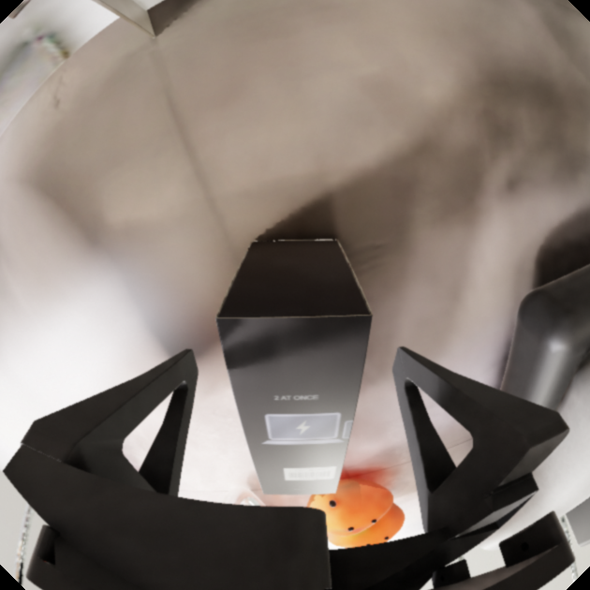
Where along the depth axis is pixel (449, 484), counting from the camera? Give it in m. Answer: 0.063 metres
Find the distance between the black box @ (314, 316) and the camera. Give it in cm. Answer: 10.2 centimetres
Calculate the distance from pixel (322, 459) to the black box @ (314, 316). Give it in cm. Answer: 10.9 centimetres
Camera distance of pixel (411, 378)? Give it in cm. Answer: 9.7 centimetres
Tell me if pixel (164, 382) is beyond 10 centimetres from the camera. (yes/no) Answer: No
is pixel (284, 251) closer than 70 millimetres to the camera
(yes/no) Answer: No
